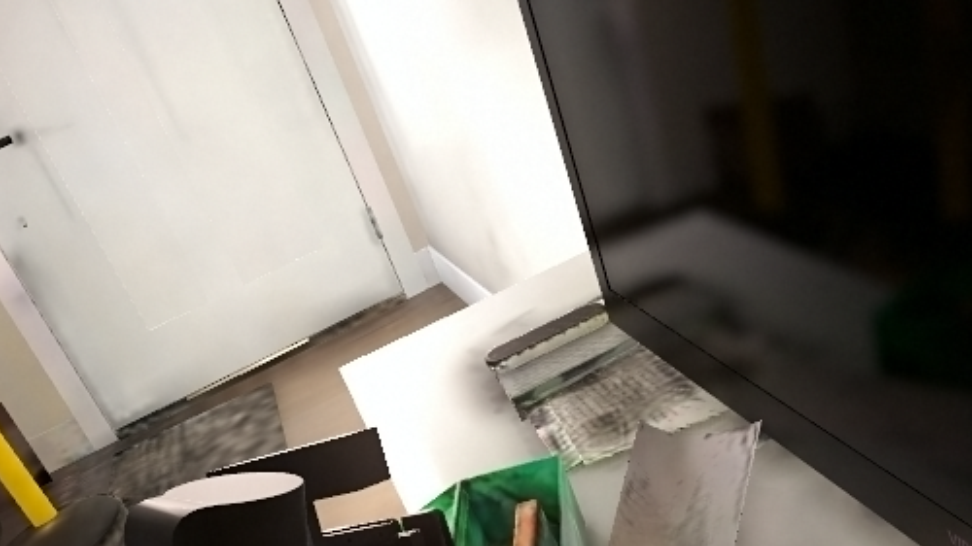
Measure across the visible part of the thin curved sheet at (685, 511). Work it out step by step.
Real span ~ 8.8 cm
Edge pixels: (620, 498), (738, 523)
Apparent span = sqrt((738 - 620)**2 + (523 - 498)**2) = 121 px
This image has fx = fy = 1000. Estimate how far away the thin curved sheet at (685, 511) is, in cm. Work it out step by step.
Distance from the camera = focal length * real span / apparent span = 1000 * 8.8 / 121 = 72.7 cm
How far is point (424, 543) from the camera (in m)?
0.480
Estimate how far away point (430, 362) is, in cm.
111.6
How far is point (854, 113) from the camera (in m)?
0.455
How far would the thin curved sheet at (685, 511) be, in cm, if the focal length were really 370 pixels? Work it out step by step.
Distance from the camera = focal length * real span / apparent span = 370 * 8.8 / 121 = 26.9 cm
